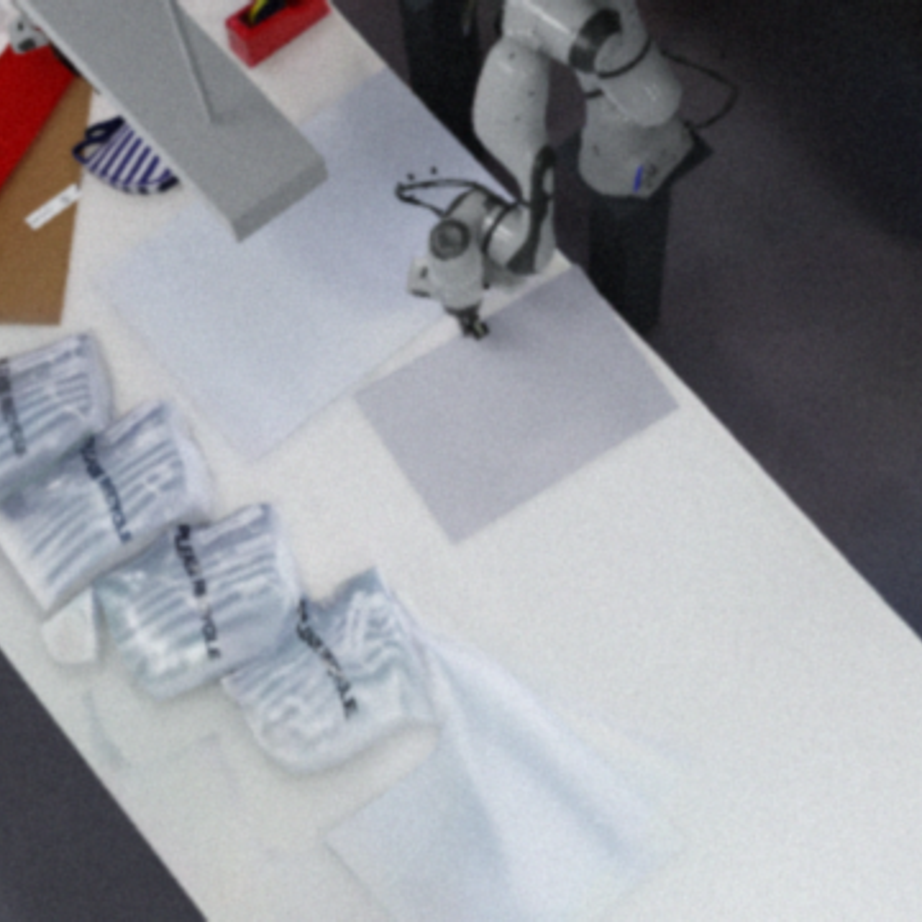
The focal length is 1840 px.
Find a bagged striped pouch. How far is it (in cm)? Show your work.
Location: (139, 459)
Edges: (35, 596), (207, 463)
Size in the image = √((207 − 35)² + (596 − 463)²) = 217 px
True size ≈ 35.8 cm
Distance = focal length × true size / size in the image = 1840 × 35.8 / 217 = 303.6 cm
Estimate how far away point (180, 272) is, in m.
3.339
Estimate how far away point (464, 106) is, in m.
4.087
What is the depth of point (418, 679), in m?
3.055
